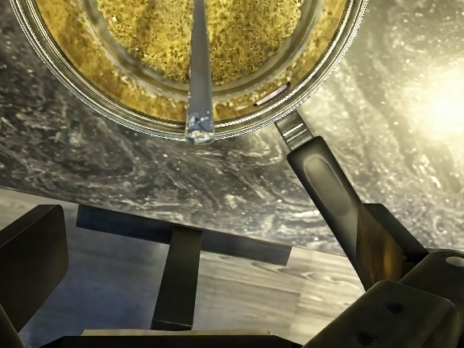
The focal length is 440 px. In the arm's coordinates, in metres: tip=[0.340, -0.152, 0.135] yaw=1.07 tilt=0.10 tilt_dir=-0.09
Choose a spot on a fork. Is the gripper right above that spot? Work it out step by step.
Fork: pixel (197, 128)
Where the gripper would land: (222, 106)
Offset right in the picture ≈ -0.012 m
Offset up in the picture ≈ 0.007 m (measured parallel to the ground, though from here the point appears below the landing spot)
Picture right, in the arm's axes = (cos(yaw), sin(yaw)) = (cos(1.07), sin(1.07)) = (0.480, 0.877)
Picture up, in the arm's axes = (-sin(yaw), cos(yaw)) = (-0.877, 0.480)
Move = offset right · picture right + offset up · picture up = -0.012 · (0.480, 0.877) + 0.007 · (-0.877, 0.480) = (-0.012, -0.007) m
Target = tip + move = (0.340, -0.152) + (-0.012, -0.007) = (0.328, -0.159) m
Length of the move = √((-0.012)² + (-0.007)²) = 0.014 m
Lined up (within 0.02 m)? 0.014 < 0.02, so yes
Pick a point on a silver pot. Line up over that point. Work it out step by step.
Silver pot: pixel (332, 196)
Where the gripper would land: (222, 106)
Offset right in the picture ≈ 0.060 m
Offset up in the picture ≈ -0.029 m
Picture right, in the arm's axes = (cos(yaw), sin(yaw)) = (cos(1.07), sin(1.07)) = (0.480, 0.877)
Picture up, in the arm's axes = (-sin(yaw), cos(yaw)) = (-0.877, 0.480)
Move = offset right · picture right + offset up · picture up = 0.060 · (0.480, 0.877) + (-0.029) · (-0.877, 0.480) = (0.054, 0.039) m
Target = tip + move = (0.340, -0.152) + (0.054, 0.039) = (0.394, -0.113) m
Length of the move = √(0.054² + 0.039²) = 0.067 m
Lined up before the move (within 0.02 m)? 0.067 ≥ 0.02, so no
